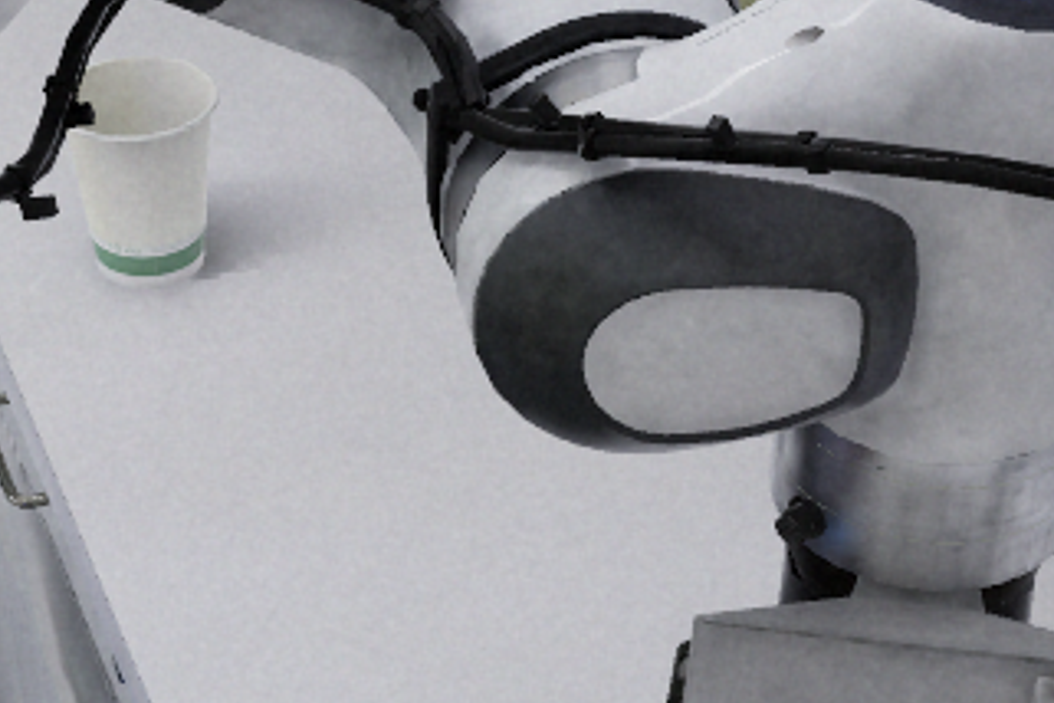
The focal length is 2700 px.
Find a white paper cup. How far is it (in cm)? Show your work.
Pixel: (159, 198)
Endpoints: (125, 285), (149, 56)
Size in pixels = √((149 - 125)² + (285 - 56)²) = 230 px
Actual size ≈ 12.7 cm
Distance = focal length × actual size / size in pixels = 2700 × 12.7 / 230 = 149.1 cm
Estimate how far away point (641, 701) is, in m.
1.250
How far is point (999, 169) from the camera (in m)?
0.596
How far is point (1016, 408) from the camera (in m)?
0.710
